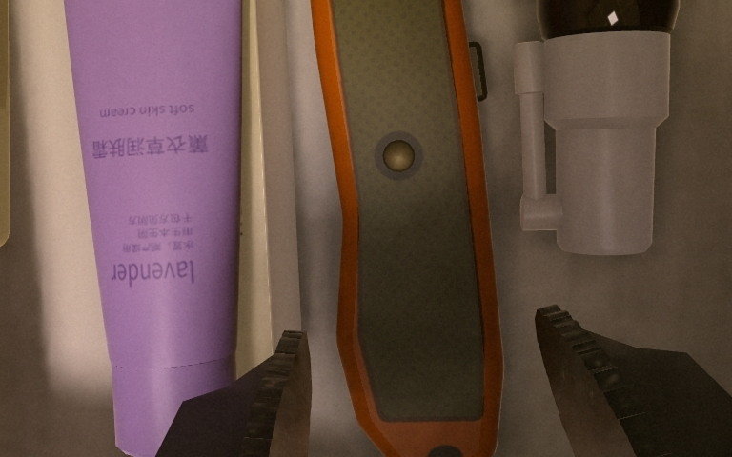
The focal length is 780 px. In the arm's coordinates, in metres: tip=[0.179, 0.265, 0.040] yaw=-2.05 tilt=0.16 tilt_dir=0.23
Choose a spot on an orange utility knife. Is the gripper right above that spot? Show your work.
Orange utility knife: pixel (420, 222)
Going straight down, the gripper lands at: (425, 322)
Offset right in the picture ≈ 0.002 m
Offset up in the picture ≈ 0.020 m
Picture right, in the arm's axes = (cos(yaw), sin(yaw)) = (cos(-2.05), sin(-2.05)) = (-0.461, -0.887)
Picture up, in the arm's axes = (-sin(yaw), cos(yaw)) = (0.887, -0.461)
Move = offset right * picture right + offset up * picture up = 0.002 * (-0.461, -0.887) + 0.020 * (0.887, -0.461) = (0.017, -0.011) m
Target = tip + move = (0.179, 0.265) + (0.017, -0.011) = (0.196, 0.254) m
Distance to move = sqrt(0.017^2 + (-0.011)^2) = 0.02025 m
Lined up (within 0.02 m)? 0.02025 >= 0.02, so no
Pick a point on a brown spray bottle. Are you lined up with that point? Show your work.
Brown spray bottle: pixel (534, 208)
Going straight down, the gripper lands at: (425, 322)
Offset right in the picture ≈ 0.024 m
Offset up in the picture ≈ 0.021 m
Picture right, in the arm's axes = (cos(yaw), sin(yaw)) = (cos(-2.05), sin(-2.05)) = (-0.461, -0.887)
Picture up, in the arm's axes = (-sin(yaw), cos(yaw)) = (0.887, -0.461)
Move = offset right * picture right + offset up * picture up = 0.024 * (-0.461, -0.887) + 0.021 * (0.887, -0.461) = (0.008, -0.031) m
Target = tip + move = (0.179, 0.265) + (0.008, -0.031) = (0.187, 0.234) m
Distance to move = sqrt(0.008^2 + (-0.031)^2) = 0.032 m
Lined up (within 0.02 m)? 0.032 >= 0.02, so no
